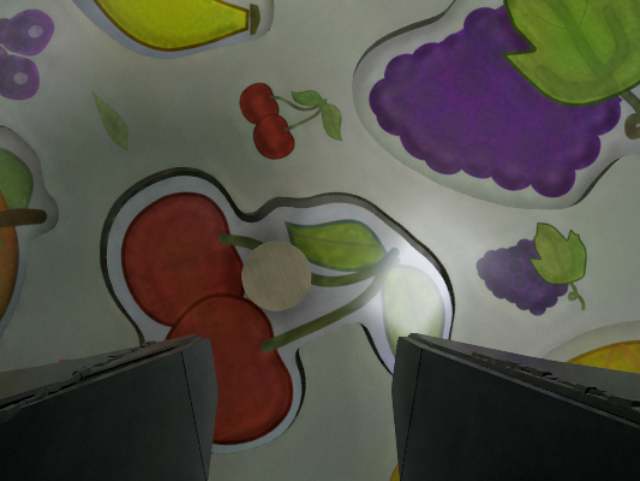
I want to know how far the spot at (196, 449) is from the camera. Answer in millimeters. Leave out the unit.
76

Say the depth of the spot at (153, 300). Answer in millimeters. Leave out the unit.
128

Length of the straight line joining the spot at (109, 310) and the spot at (227, 149) (millimeters)? Leave out the unit.
40

Tell me the distance between the camera and the spot at (274, 197). Answer in millimeters. Leave out the unit.
131

How far away from the viewer does the spot at (227, 149) sit (millimeters)? Leave out the unit.
131

For this image, determine the depth of the spot at (418, 138). Answer in millimeters. Leave out the unit.
135

